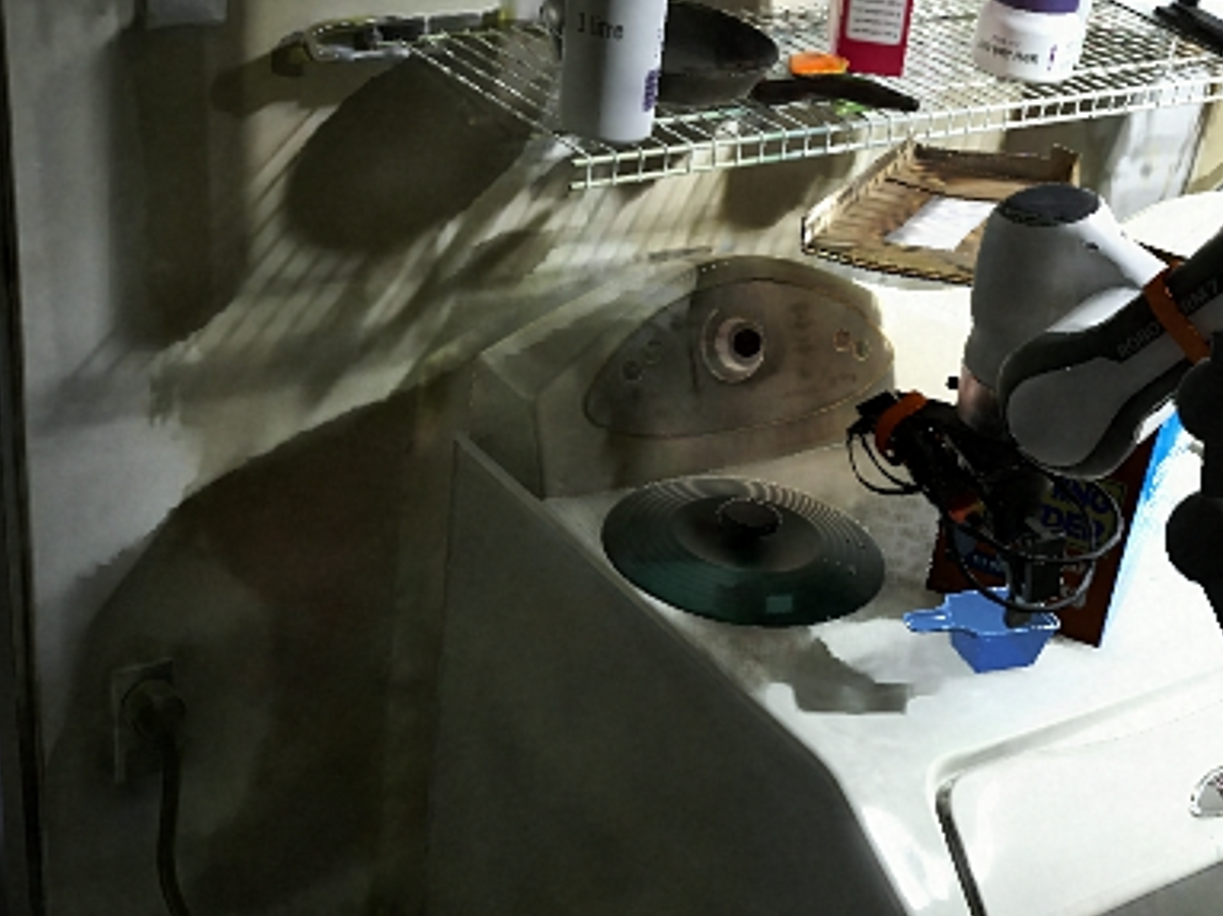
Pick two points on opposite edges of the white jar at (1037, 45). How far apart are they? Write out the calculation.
Real size: about 10.1 cm
Endpoints: (974, 33), (1075, 53)
Apparent size = sqrt((1075 - 974)^2 + (53 - 33)^2) = 103 px
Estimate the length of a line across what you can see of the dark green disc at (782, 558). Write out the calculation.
Real size: about 24.2 cm
Endpoints: (603, 523), (883, 579)
Apparent size = sqrt((883 - 603)^2 + (579 - 523)^2) = 286 px
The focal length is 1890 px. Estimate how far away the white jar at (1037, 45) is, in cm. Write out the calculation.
Distance = focal length * real size / apparent size = 1890 * 10.1 / 103 = 185.3 cm
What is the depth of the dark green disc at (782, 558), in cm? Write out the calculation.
Distance = focal length * real size / apparent size = 1890 * 24.2 / 286 = 159.9 cm
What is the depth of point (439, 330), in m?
1.90
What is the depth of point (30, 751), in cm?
182.6
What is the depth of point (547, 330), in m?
1.67
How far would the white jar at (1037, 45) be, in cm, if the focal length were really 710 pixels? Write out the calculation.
Distance = focal length * real size / apparent size = 710 * 10.1 / 103 = 69.6 cm
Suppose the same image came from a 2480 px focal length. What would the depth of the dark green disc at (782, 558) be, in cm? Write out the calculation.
Distance = focal length * real size / apparent size = 2480 * 24.2 / 286 = 209.8 cm
